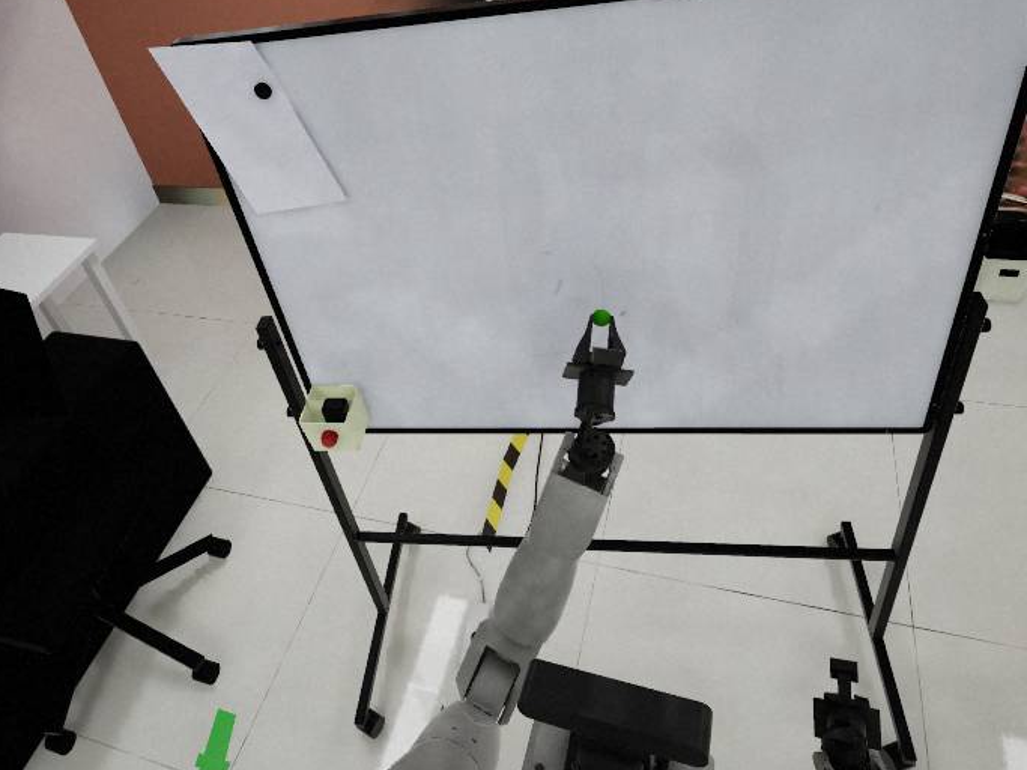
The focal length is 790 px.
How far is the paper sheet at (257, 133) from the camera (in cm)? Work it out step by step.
Real size ≈ 30.4 cm
Edge pixels: (199, 45), (305, 205)
Size in pixels = √((305 − 199)² + (205 − 45)²) = 192 px
Depth = focal length × real size / size in pixels = 790 × 30.4 / 192 = 125.1 cm
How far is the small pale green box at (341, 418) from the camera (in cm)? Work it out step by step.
Real size ≈ 14.8 cm
Edge pixels: (299, 418), (368, 418)
Size in pixels = 368 − 299 = 69 px
Depth = focal length × real size / size in pixels = 790 × 14.8 / 69 = 169.4 cm
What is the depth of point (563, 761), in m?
0.811
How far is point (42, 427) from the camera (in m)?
2.170
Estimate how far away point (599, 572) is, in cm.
227.1
